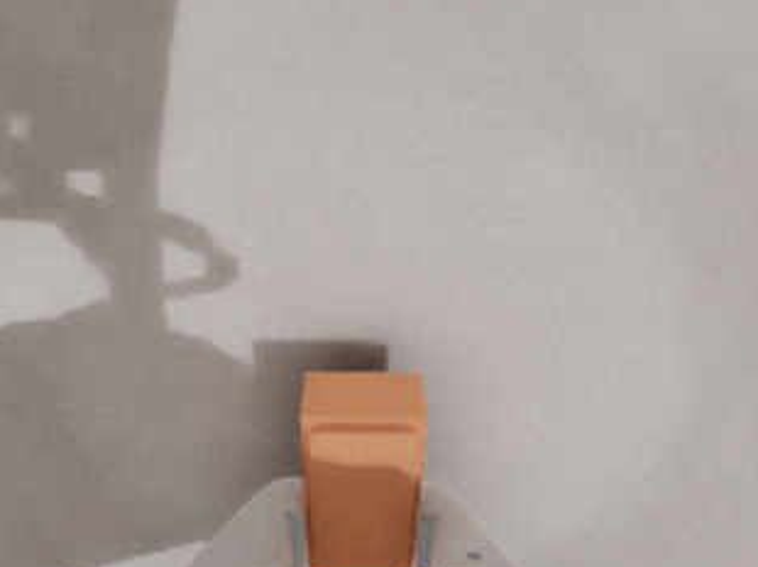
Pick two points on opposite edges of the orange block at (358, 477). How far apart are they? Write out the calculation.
Actual span ~ 1.6 cm
Edge pixels: (303, 477), (422, 477)
Span in pixels = 422 - 303 = 119 px
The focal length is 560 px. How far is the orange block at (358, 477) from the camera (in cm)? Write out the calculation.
Depth = focal length * actual span / span in pixels = 560 * 1.6 / 119 = 7.5 cm
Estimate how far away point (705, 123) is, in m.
0.063
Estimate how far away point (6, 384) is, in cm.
8.6
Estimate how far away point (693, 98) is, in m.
0.061
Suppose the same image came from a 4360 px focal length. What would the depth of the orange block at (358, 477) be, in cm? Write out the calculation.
Depth = focal length * actual span / span in pixels = 4360 * 1.6 / 119 = 58.6 cm
